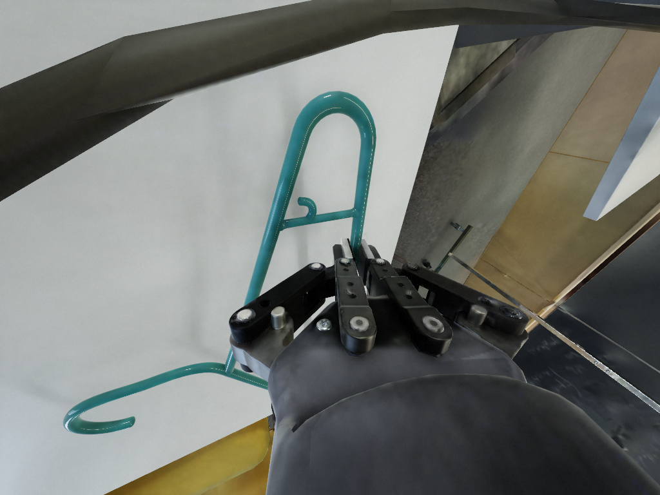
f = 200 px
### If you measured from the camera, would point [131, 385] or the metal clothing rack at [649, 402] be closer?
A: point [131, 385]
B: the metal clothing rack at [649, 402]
A: point [131, 385]

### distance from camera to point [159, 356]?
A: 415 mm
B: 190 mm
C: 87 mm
B: 190 mm

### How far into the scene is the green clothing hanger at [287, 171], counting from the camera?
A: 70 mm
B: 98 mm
B: 98 mm

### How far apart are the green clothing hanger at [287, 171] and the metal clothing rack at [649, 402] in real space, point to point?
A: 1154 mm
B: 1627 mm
B: 1627 mm

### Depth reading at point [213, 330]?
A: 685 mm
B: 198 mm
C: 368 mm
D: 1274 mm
B: 198 mm

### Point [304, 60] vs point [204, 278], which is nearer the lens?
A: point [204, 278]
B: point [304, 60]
B: point [304, 60]

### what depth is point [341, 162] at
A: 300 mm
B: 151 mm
B: 151 mm

